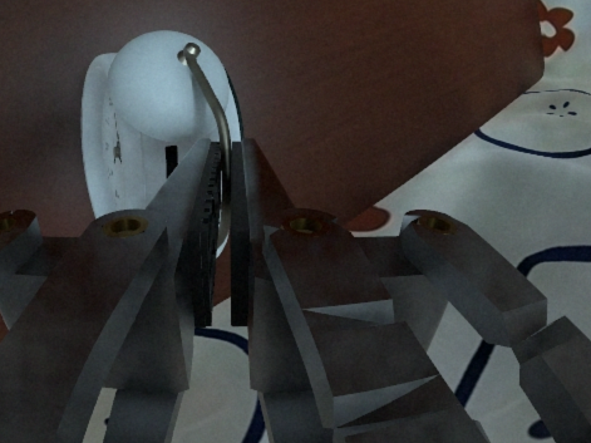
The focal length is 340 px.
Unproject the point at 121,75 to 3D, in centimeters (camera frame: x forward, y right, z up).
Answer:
(9.9, -5.8, 5.0)

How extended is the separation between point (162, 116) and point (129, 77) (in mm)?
18

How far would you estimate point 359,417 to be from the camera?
0.067 ft

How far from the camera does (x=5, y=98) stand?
16.3 cm

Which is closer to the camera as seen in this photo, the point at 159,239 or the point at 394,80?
the point at 159,239

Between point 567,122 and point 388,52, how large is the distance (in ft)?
0.81

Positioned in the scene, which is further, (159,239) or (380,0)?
(380,0)

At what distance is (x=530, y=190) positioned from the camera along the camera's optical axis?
258mm

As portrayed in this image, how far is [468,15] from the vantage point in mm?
348

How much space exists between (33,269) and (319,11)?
294mm

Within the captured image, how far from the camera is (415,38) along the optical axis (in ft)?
1.04

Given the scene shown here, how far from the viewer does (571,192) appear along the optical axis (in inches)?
9.07

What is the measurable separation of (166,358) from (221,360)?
0.735ft

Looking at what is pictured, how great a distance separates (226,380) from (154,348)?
0.21 metres

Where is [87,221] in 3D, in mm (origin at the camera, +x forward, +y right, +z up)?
(225, -155, -1)

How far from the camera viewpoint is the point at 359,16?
0.28 metres

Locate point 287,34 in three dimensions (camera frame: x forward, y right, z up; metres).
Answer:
(0.251, -0.002, 0.151)

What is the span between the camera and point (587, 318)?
164 mm

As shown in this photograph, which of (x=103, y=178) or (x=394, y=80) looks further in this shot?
(x=394, y=80)

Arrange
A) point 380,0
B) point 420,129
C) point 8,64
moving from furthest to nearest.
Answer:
point 420,129
point 380,0
point 8,64

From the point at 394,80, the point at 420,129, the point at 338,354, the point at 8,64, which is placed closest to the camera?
the point at 338,354

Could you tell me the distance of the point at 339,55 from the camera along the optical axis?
28.1cm

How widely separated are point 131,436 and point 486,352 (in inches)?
8.92
